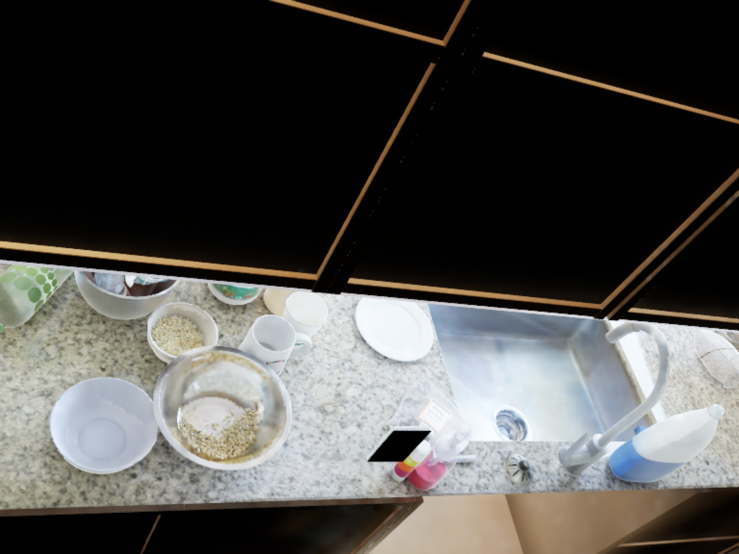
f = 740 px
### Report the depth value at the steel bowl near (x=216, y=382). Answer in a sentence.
The camera is 1.38 m from the steel bowl near (x=216, y=382).

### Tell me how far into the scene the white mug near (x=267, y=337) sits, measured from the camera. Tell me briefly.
1.47 m.

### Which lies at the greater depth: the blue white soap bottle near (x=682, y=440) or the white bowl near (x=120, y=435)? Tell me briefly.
the blue white soap bottle

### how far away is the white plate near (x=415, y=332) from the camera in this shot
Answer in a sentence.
The depth is 1.68 m.

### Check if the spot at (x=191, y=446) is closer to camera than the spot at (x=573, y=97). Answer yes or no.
No

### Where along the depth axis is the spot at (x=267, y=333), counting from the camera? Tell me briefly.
Maybe 1.46 m.

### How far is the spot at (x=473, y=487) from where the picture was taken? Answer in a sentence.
That's 1.48 m.

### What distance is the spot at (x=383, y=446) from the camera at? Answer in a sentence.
The depth is 1.20 m.

